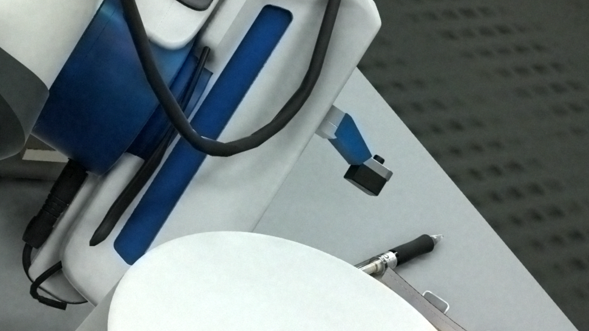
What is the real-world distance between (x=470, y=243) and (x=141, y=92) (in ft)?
1.40

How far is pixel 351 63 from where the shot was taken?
842 millimetres

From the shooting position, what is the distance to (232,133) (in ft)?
2.72

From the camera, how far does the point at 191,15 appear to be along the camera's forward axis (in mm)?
807

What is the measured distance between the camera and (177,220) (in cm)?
82.4

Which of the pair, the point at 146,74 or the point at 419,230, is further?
the point at 419,230

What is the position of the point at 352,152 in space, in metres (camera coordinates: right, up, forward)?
(0.029, 0.006, 0.851)

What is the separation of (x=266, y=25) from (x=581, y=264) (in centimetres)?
202.6

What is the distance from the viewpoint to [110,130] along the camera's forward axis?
79.7 cm

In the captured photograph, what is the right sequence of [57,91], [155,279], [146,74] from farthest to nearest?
[57,91] > [146,74] > [155,279]

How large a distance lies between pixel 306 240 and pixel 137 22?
1.304ft

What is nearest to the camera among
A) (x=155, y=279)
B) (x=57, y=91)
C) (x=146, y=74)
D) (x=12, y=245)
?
(x=155, y=279)

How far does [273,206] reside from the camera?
1105 mm

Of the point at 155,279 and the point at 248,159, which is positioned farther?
the point at 248,159

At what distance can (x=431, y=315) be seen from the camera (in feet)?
2.81

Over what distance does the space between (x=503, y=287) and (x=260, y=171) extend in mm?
355

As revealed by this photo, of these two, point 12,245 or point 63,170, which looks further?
point 12,245

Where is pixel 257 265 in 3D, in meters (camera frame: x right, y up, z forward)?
(-0.012, -0.034, 0.587)

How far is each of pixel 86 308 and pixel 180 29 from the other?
224 mm

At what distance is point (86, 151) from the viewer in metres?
0.81

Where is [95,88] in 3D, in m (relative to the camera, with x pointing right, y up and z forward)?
(-0.091, 0.035, 0.789)

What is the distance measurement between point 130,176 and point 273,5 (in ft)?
0.35

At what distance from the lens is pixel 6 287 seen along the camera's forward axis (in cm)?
95.1
